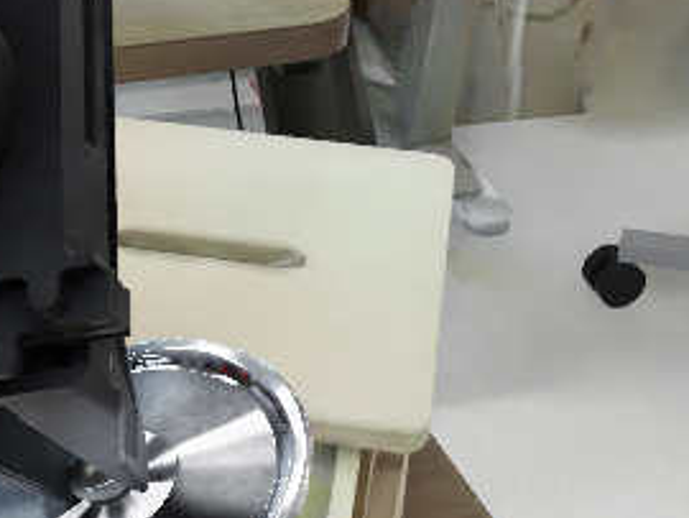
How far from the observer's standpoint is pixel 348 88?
1.973ft

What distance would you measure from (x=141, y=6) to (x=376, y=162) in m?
0.116

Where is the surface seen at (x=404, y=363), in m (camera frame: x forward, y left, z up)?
(0.427, -0.017, -0.029)

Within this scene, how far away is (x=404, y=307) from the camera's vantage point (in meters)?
0.450

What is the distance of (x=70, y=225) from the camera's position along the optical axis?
0.264 m

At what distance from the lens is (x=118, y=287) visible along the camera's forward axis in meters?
0.265

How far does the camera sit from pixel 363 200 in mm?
497

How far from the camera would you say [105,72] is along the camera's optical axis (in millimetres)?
314

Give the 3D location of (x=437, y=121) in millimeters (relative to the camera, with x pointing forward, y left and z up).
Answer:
(2176, -128, 192)

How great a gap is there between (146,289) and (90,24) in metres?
0.153

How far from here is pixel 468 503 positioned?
544 mm

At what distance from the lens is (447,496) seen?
1.793ft

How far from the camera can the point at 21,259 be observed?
26.0 centimetres

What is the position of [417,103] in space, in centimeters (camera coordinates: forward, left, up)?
(216.4, -9.9, 21.6)
